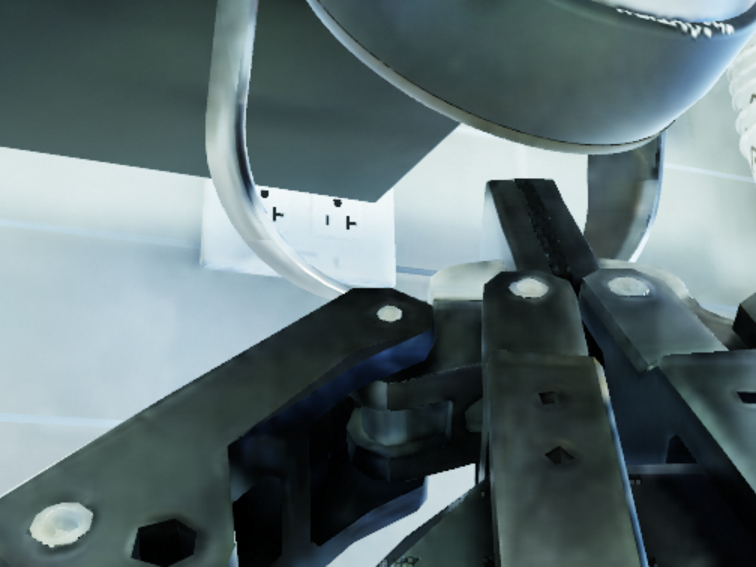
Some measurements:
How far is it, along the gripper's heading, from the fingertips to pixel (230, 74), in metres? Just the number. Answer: 0.072
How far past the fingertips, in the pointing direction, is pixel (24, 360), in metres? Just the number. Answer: 0.276
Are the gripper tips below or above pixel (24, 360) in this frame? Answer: above
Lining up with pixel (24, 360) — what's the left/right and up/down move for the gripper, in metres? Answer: left 0.191, then down 0.203
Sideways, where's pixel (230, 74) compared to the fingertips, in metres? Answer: left 0.056
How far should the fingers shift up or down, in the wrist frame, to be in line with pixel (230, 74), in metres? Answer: up 0.008
